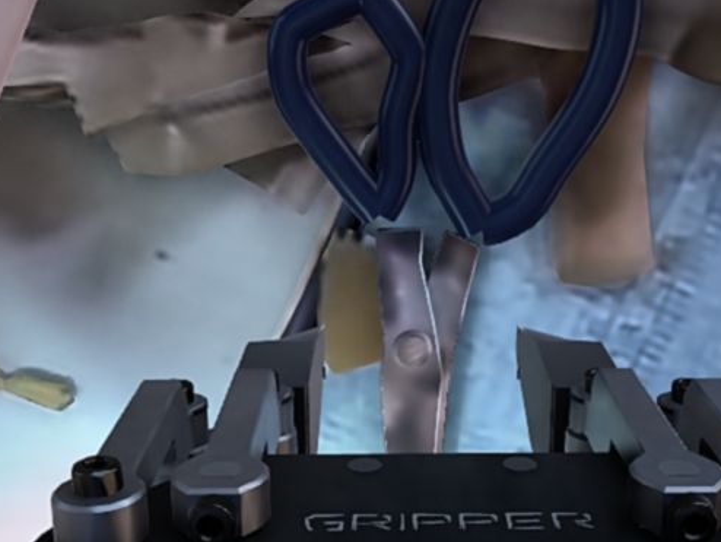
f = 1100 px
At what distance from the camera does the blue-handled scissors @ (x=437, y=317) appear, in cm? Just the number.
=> 27.1
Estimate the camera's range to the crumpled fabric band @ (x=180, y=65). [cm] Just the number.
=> 25.7
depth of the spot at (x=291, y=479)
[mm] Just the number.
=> 136
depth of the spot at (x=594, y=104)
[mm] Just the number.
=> 251
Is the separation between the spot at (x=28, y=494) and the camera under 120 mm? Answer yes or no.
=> no
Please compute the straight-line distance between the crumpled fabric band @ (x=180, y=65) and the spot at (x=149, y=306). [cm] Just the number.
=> 6.6
